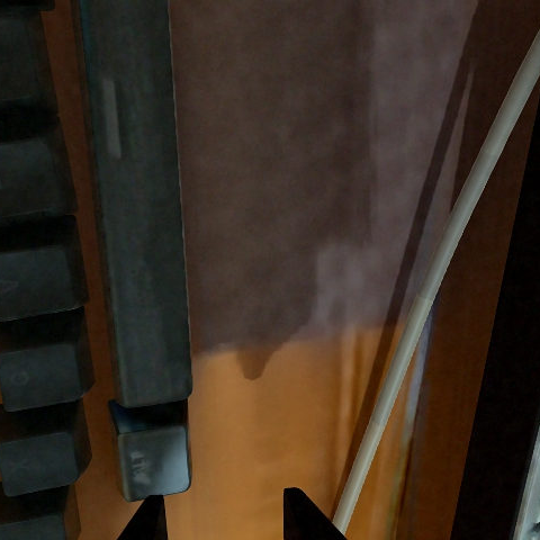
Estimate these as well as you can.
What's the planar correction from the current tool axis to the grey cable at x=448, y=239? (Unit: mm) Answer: Right by 53 mm and up by 44 mm.
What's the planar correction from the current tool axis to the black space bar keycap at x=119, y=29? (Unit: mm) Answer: Left by 18 mm and up by 87 mm.
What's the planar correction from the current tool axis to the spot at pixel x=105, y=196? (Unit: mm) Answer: Left by 21 mm and up by 59 mm.
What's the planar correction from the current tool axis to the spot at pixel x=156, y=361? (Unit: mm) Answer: Left by 13 mm and up by 25 mm.
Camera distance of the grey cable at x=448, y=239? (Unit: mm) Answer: Approximately 124 mm.
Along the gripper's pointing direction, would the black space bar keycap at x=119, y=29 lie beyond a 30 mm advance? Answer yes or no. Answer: No.
